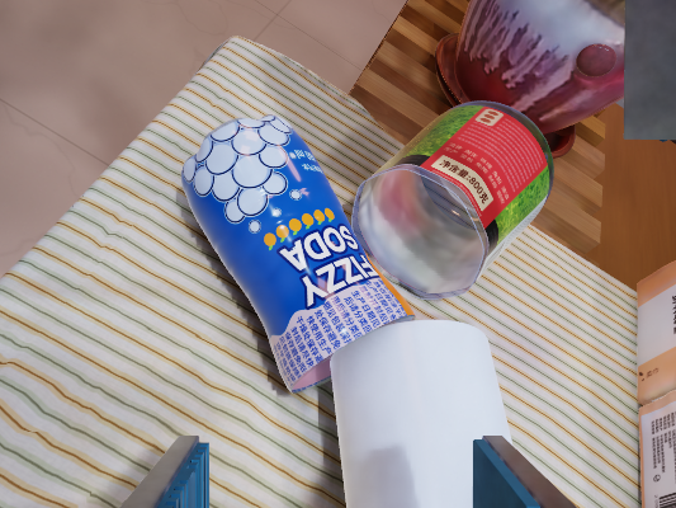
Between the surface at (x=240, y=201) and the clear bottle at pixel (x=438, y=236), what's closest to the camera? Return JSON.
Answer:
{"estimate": "surface at (x=240, y=201)"}
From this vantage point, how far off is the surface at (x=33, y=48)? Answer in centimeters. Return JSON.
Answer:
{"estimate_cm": 132.4}
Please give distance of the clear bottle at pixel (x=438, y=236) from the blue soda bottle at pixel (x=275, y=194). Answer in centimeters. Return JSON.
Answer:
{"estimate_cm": 16.1}
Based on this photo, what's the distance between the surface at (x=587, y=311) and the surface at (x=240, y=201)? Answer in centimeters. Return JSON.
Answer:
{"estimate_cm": 27.9}
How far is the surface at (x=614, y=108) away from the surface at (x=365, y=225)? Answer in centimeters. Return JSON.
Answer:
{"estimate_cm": 119.8}
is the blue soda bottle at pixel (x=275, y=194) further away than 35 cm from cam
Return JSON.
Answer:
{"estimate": false}
